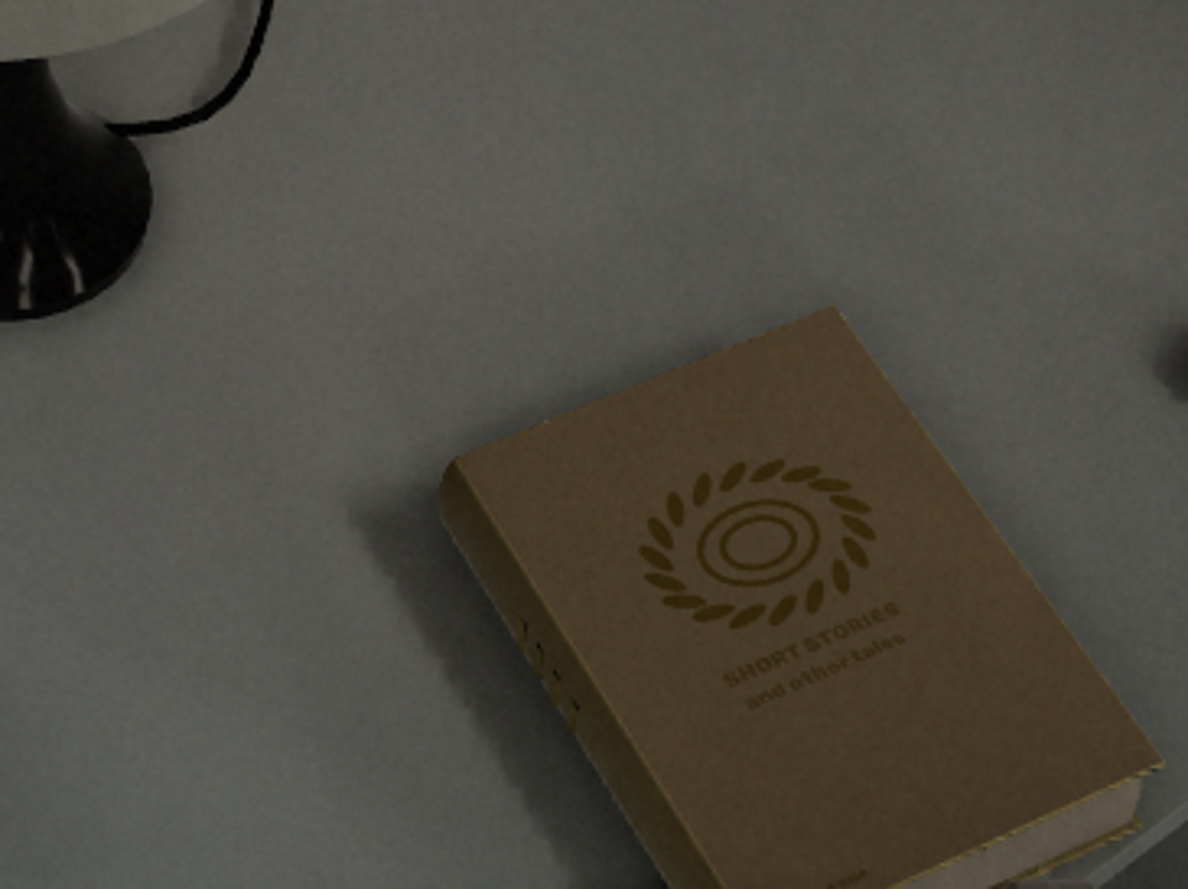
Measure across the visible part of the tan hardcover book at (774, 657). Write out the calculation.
Physical size ≈ 16.5 cm
Edge pixels: (596, 770), (992, 521)
Size in pixels = √((992 - 596)² + (770 - 521)²) = 468 px
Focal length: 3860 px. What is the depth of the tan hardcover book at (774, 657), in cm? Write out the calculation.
Depth = focal length × physical size / size in pixels = 3860 × 16.5 / 468 = 136.1 cm
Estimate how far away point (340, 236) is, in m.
1.455
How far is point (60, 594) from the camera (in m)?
1.350
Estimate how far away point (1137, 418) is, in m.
1.416
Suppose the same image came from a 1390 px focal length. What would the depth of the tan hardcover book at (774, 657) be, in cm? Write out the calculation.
Depth = focal length × physical size / size in pixels = 1390 × 16.5 / 468 = 49.0 cm
